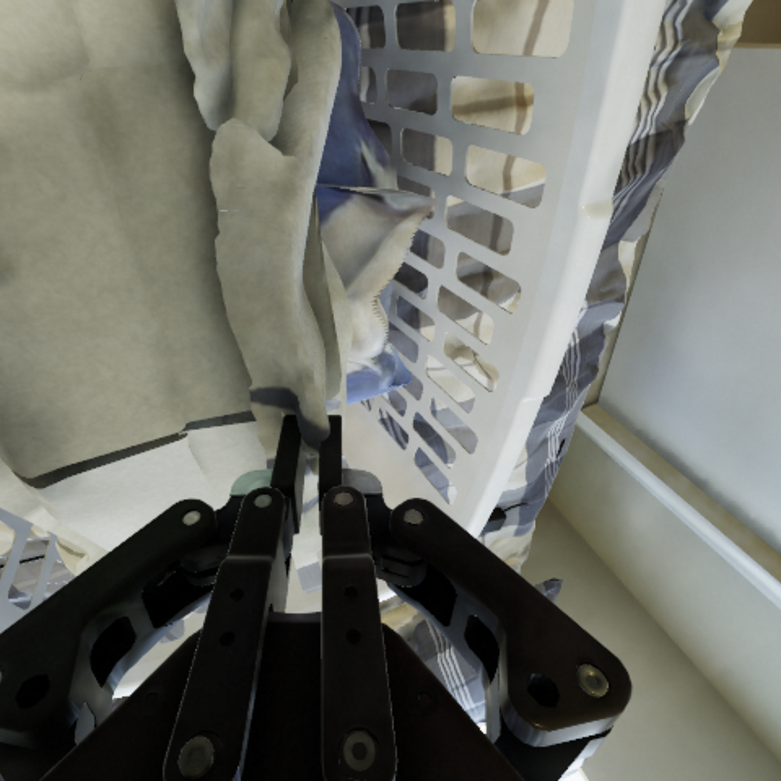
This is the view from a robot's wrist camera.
I need the distance from the fingertips to the white laundry basket at pixel [575, 226]. Measure in mm. Return JSON.
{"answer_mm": 172}
